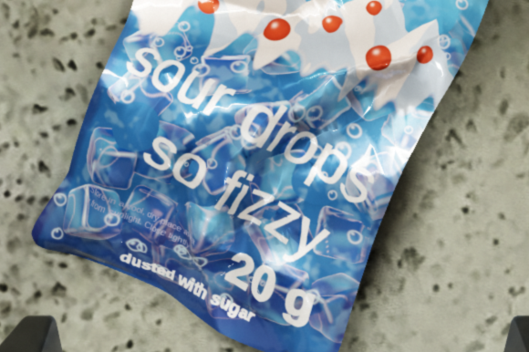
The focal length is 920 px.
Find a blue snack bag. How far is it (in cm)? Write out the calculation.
Location: (239, 25)
Opposite edges: (117, 40), (414, 146)
Size in the image = sqrt((414 - 117)^2 + (146 - 40)^2) = 315 px
True size: about 7.7 cm
Distance = focal length * true size / size in the image = 920 * 7.7 / 315 = 22.5 cm
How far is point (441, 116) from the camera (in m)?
0.24
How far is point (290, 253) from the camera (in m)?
0.23
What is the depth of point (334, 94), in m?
0.22
